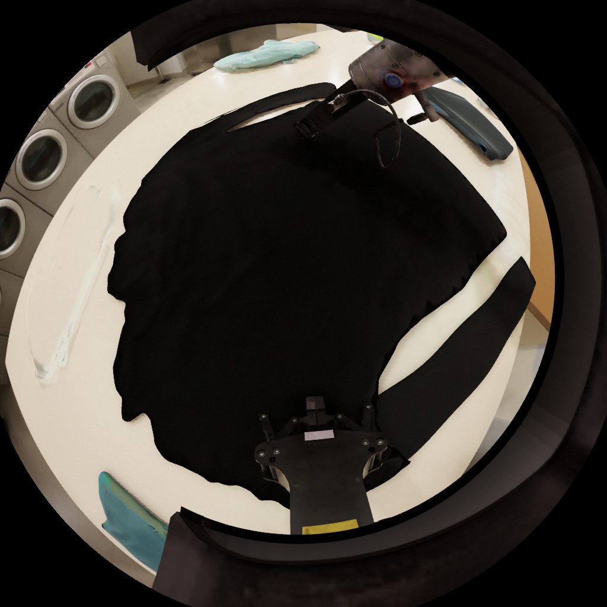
The crumpled mint cloth at pixel (265, 55) closer than the point at (302, 297)?
=> No.
what's the real distance the crumpled mint cloth at pixel (265, 55) to the point at (482, 322)
I need it in m.
=> Around 0.743m.
Which is closest to the camera between the point at (348, 407) and the point at (324, 211)?
=> The point at (348, 407).
which is nearer, the point at (516, 278) or the point at (541, 284)
=> The point at (516, 278).
What's the distance between the point at (516, 278) and the point at (302, 297) in m?
=> Around 0.305m.
